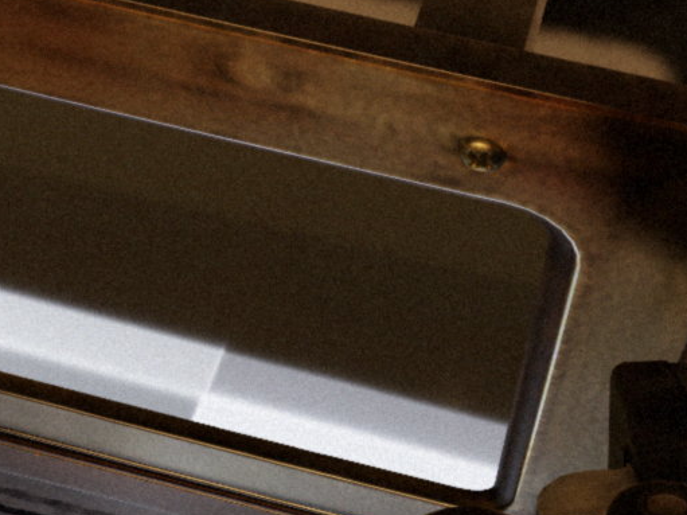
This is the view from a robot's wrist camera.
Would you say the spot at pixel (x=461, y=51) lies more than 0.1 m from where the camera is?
yep

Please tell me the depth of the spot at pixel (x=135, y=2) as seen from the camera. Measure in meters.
0.197 m

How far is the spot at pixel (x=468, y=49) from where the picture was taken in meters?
0.191 m

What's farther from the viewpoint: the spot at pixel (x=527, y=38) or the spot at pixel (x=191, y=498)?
the spot at pixel (x=191, y=498)

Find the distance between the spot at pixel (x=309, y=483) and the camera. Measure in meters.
0.342 m

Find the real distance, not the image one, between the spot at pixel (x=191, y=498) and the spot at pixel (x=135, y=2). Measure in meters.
0.207 m

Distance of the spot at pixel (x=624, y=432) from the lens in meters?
0.152 m

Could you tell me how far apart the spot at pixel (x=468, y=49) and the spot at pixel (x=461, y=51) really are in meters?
0.001 m

